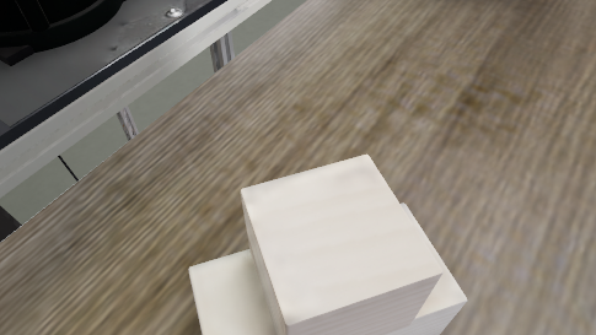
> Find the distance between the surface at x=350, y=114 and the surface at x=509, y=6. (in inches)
My estimate is 5 inches.
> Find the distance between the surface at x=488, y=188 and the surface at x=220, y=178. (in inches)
My estimate is 4 inches.
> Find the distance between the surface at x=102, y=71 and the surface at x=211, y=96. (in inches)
My estimate is 2 inches.
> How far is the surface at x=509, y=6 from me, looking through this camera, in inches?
About 10 inches.
